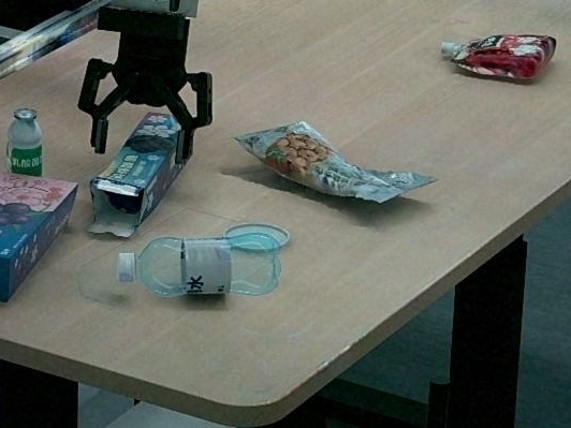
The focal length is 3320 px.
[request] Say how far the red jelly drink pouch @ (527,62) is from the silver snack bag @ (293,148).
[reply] About 0.43 m
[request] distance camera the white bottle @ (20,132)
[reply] About 3.59 m
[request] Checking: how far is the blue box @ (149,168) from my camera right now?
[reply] About 3.64 m
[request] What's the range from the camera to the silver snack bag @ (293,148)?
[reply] About 3.73 m
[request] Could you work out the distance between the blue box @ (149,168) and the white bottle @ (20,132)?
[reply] About 0.15 m
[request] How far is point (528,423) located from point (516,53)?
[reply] About 0.87 m
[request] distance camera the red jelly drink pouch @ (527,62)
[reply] About 4.03 m
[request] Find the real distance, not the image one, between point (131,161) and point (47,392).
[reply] About 0.30 m
